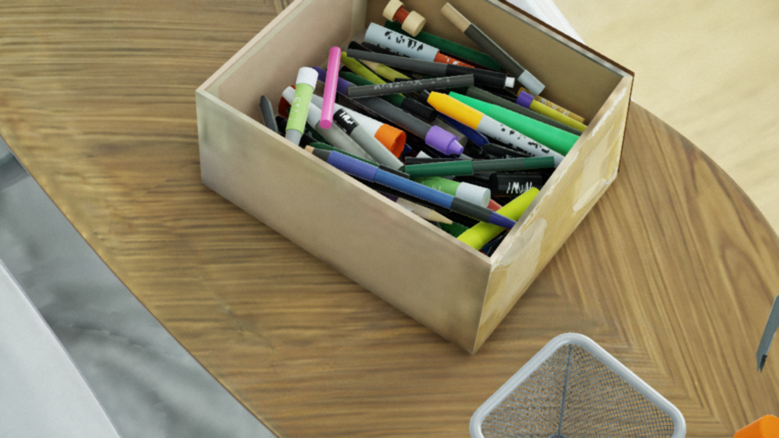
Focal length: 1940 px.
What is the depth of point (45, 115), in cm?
141.6
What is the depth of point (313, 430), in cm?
128.8
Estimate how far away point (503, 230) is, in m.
1.338
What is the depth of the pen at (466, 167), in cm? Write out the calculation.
Actual span ≈ 10.4 cm
Edge pixels: (404, 170), (554, 163)
Span in the image = √((554 - 404)² + (170 - 163)²) = 150 px
Distance = focal length · actual span / span in the image = 1940 · 10.4 / 150 = 134.5 cm
